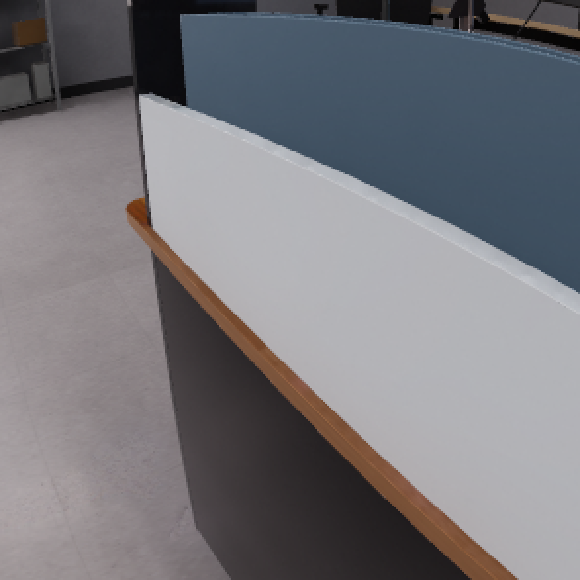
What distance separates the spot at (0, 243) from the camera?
roughly 49.4 inches
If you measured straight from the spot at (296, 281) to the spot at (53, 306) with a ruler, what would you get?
roughly 41.0 inches
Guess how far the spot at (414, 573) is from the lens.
roughly 7.1 inches
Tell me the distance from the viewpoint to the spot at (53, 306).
roughly 40.7 inches
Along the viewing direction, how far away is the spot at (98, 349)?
roughly 36.7 inches
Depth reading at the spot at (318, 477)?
roughly 8.9 inches
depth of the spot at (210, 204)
roughly 8.9 inches
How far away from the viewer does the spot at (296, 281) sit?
roughly 7.2 inches
